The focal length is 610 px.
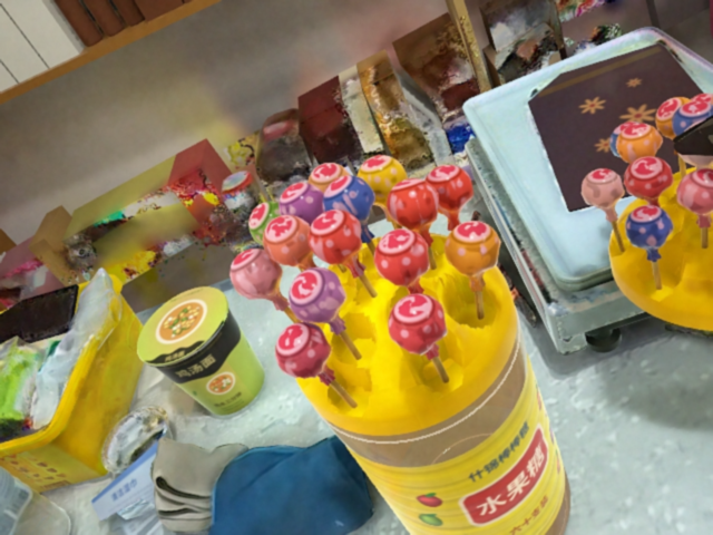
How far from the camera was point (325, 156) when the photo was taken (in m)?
1.462

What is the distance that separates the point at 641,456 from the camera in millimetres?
478

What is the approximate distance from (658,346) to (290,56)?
121.6cm

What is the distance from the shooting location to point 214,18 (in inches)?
56.61

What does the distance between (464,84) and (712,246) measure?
3.647ft

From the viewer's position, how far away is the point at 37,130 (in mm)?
1574

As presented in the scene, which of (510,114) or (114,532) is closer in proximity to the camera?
(114,532)

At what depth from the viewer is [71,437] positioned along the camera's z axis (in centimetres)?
63.9

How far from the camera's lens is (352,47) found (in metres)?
1.509

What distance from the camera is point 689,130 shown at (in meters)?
0.338

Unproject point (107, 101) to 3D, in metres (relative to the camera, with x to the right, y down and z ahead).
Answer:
(-0.631, -0.419, 1.542)

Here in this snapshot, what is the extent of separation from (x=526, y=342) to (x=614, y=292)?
4.97 inches

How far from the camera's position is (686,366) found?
1.697ft

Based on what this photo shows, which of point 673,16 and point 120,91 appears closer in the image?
point 673,16

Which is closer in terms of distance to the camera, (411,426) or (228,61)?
(411,426)

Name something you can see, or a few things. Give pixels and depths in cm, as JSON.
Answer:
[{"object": "green noodle cup", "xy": [201, 321], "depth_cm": 62.8}, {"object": "weighing scale", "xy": [508, 135], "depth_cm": 65.9}]

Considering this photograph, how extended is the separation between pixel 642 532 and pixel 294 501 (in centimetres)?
28.3

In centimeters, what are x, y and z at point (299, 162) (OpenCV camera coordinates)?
(-14.0, -25.7, 148.4)
